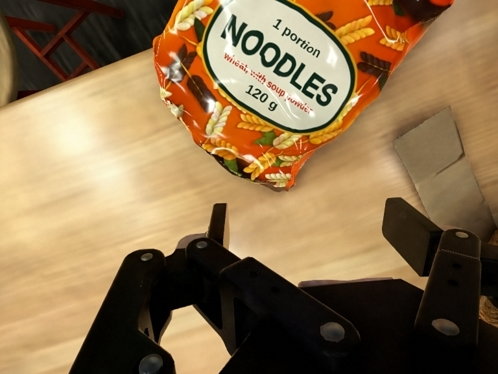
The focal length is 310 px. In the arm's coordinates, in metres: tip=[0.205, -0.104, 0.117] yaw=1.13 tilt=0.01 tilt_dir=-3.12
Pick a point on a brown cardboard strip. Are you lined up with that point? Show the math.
Brown cardboard strip: pixel (440, 183)
Where the gripper would land: (289, 177)
Error right in the image ≈ 0.124 m
Error up in the image ≈ -0.017 m
Image right, in the arm's axes = (cos(yaw), sin(yaw)) = (cos(1.13), sin(1.13)) = (0.427, 0.904)
Image up, in the arm's axes = (-sin(yaw), cos(yaw)) = (-0.904, 0.427)
Move = error right × image right + error up × image up = 0.124 × (0.427, 0.904) + (-0.017) × (-0.904, 0.427) = (0.068, 0.105) m
Target = tip + move = (0.205, -0.104) + (0.068, 0.105) = (0.273, 0.001) m
Distance to move = √(0.068² + 0.105²) = 0.125 m
Lined up (within 0.02 m)? 0.125 ≥ 0.02, so no
